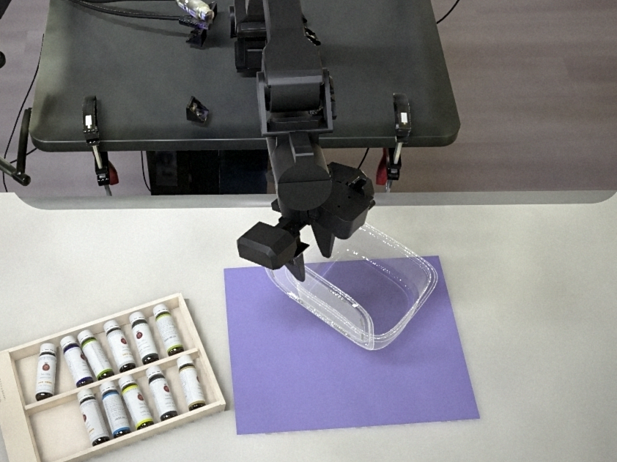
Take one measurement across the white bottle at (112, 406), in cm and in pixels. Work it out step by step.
Actual size ≈ 6.5 cm
Edges: (108, 390), (122, 435)
Size in the image = √((122 - 108)² + (435 - 390)²) = 47 px
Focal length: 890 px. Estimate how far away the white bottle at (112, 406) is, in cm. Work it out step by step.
Distance = focal length × actual size / size in the image = 890 × 6.5 / 47 = 123.1 cm
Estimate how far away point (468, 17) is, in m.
2.77
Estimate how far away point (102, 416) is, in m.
1.18
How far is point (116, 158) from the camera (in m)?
2.41
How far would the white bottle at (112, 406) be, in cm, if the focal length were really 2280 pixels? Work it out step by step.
Distance = focal length × actual size / size in the image = 2280 × 6.5 / 47 = 315.3 cm
